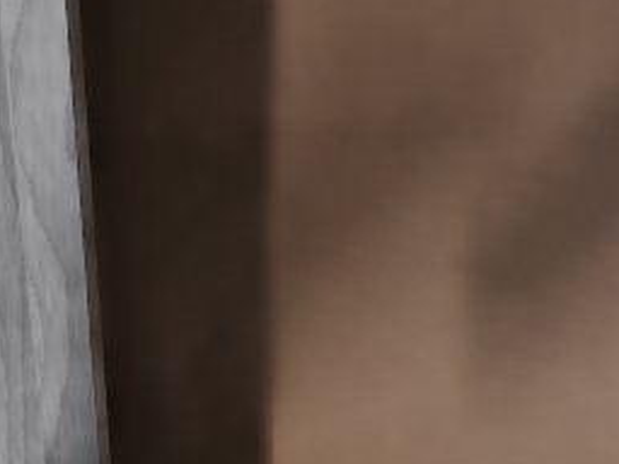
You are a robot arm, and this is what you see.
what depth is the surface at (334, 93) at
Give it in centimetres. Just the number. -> 19.3
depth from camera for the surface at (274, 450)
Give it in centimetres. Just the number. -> 22.3
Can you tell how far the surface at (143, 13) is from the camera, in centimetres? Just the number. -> 18.3
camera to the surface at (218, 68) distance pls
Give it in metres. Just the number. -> 0.189
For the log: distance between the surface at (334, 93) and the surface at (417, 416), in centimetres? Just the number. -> 6.6
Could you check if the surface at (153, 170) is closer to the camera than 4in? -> No.
